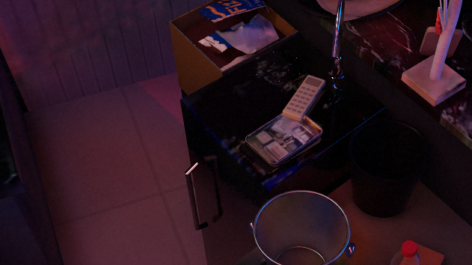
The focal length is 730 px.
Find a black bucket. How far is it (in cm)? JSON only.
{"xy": [380, 169], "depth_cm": 175.4}
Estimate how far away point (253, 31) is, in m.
1.764
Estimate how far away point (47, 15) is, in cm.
264.0
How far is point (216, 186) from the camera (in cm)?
178.1
